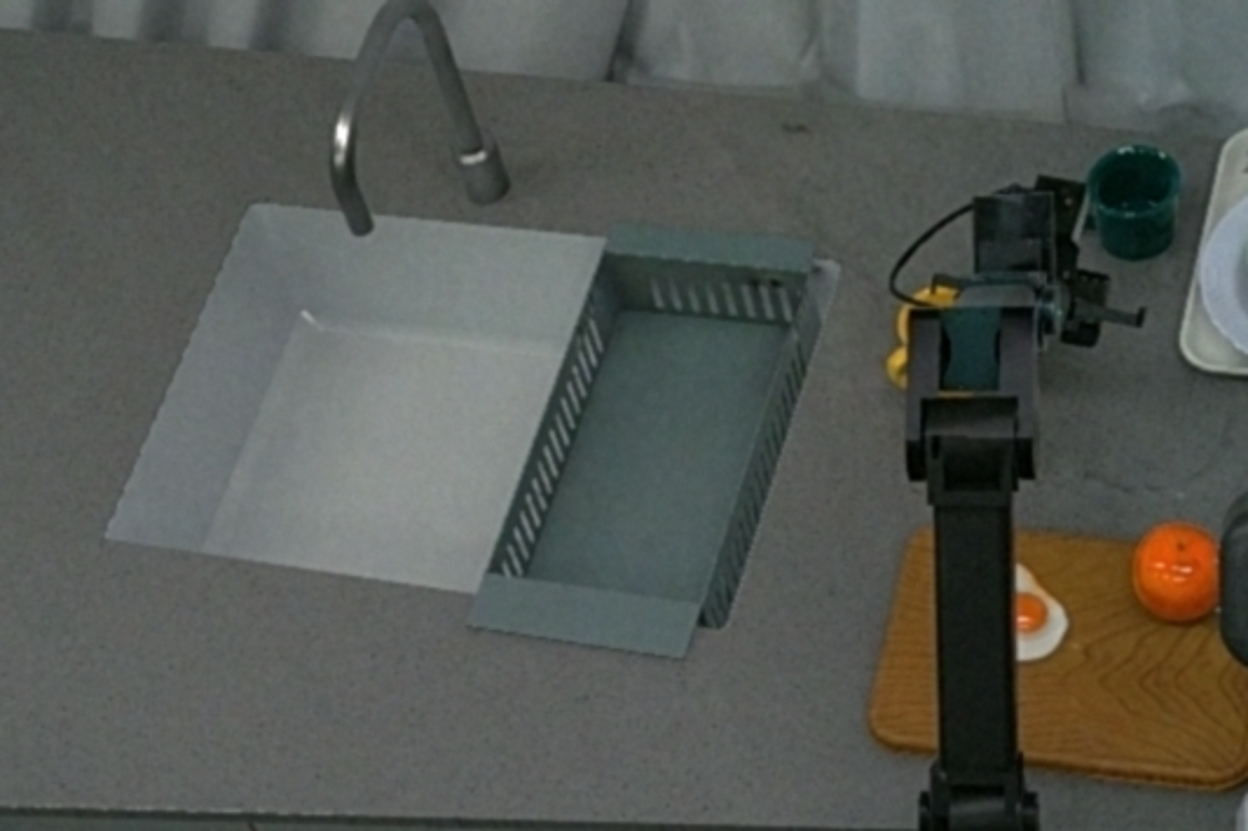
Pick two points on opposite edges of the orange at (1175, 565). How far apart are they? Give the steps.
Actual size ≈ 7.5 cm
Endpoints: (1173, 619), (1177, 524)
Apparent size = √((1177 − 1173)² + (619 − 524)²) = 95 px
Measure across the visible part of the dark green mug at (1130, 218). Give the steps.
Actual size ≈ 9.9 cm
Endpoints: (1128, 259), (1134, 145)
Apparent size = √((1134 − 1128)² + (259 − 145)²) = 114 px
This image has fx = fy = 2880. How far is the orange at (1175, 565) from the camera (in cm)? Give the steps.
Distance = focal length × actual size ÷ apparent size = 2880 × 7.5 ÷ 95 = 227.4 cm
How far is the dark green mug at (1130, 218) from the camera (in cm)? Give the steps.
Distance = focal length × actual size ÷ apparent size = 2880 × 9.9 ÷ 114 = 250.1 cm
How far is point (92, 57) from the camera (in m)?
2.98
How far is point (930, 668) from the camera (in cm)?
234.5
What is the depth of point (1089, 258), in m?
2.54
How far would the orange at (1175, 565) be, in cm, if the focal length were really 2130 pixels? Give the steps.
Distance = focal length × actual size ÷ apparent size = 2130 × 7.5 ÷ 95 = 168.2 cm
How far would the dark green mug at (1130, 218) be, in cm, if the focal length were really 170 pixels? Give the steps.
Distance = focal length × actual size ÷ apparent size = 170 × 9.9 ÷ 114 = 14.8 cm
